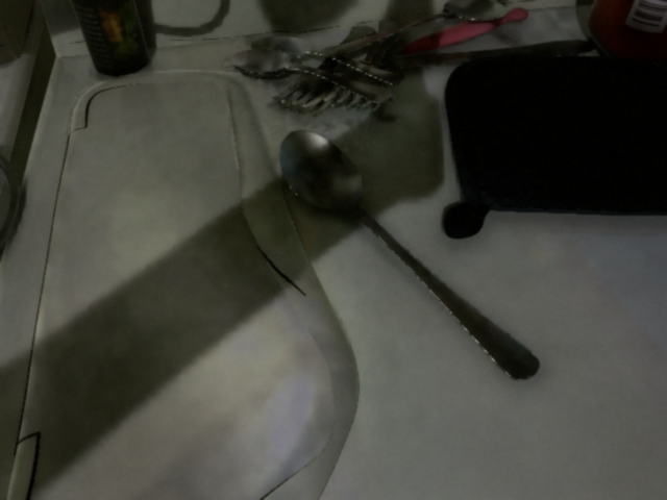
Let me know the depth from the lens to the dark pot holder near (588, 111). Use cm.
31.6 cm
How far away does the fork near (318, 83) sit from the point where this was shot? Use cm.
34.7 cm
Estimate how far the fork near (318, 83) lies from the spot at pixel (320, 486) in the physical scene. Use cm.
26.5 cm
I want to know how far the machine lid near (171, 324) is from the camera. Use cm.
21.3 cm
